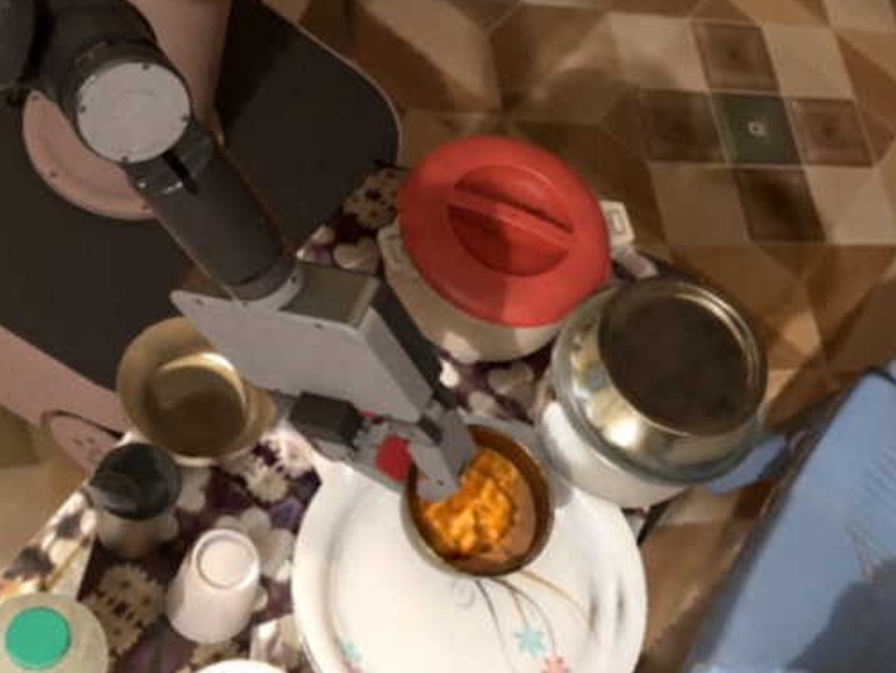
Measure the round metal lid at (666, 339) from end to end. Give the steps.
Real span ~ 15.1 cm
Endpoints: (617, 290), (747, 421)
Span in pixels = sqrt((747 - 617)**2 + (421 - 290)**2) = 185 px
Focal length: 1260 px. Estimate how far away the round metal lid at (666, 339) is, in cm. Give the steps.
Distance = focal length * real span / span in pixels = 1260 * 15.1 / 185 = 102.8 cm
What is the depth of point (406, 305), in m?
1.105
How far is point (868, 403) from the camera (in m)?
1.300
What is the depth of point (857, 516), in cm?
124.6
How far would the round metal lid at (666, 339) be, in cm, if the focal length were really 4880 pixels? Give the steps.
Distance = focal length * real span / span in pixels = 4880 * 15.1 / 185 = 398.3 cm
